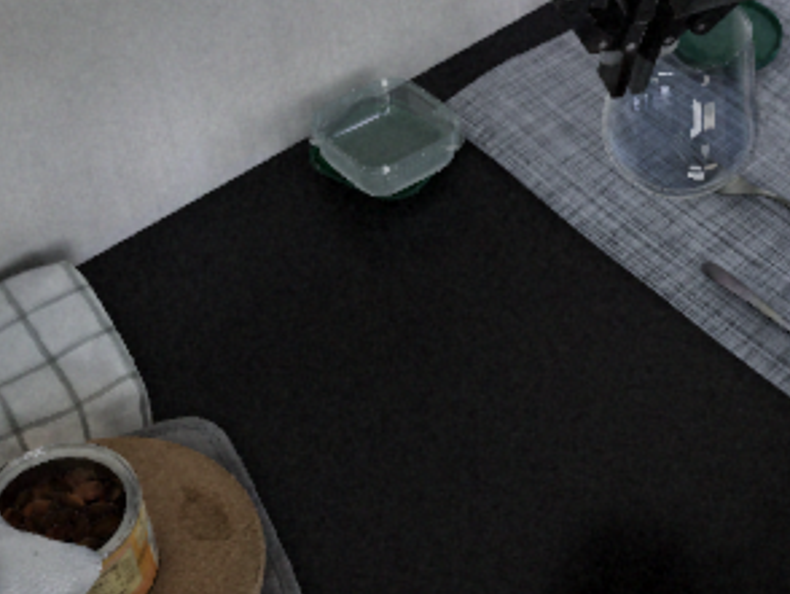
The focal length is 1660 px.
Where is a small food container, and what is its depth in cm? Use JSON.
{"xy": [380, 122], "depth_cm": 118.1}
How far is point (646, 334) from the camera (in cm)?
106.4
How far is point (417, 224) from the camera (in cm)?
112.4
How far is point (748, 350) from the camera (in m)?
1.055
